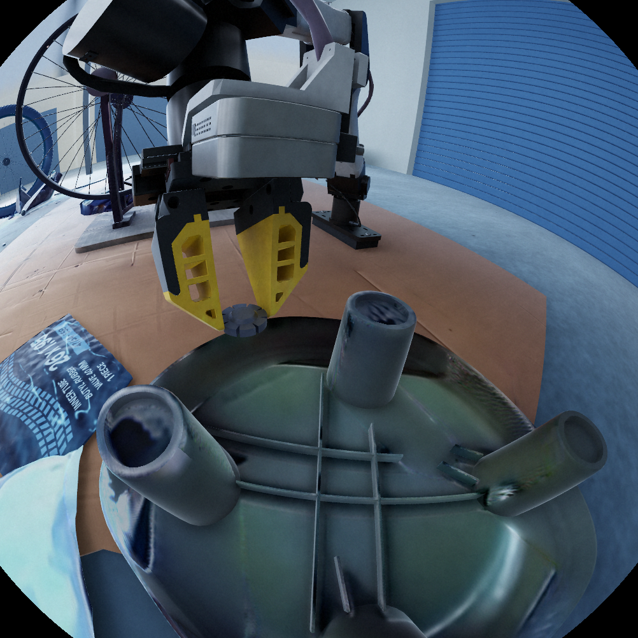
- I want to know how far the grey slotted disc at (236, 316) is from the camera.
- Estimated at 0.156 metres.
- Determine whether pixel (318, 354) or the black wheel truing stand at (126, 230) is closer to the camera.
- Pixel (318, 354), it seems.
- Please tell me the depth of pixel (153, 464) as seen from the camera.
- Around 0.097 metres.
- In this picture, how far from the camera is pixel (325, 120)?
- It's about 0.069 metres away.
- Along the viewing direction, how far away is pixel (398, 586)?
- Its depth is about 0.118 metres.
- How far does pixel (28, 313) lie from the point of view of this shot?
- 0.283 metres.
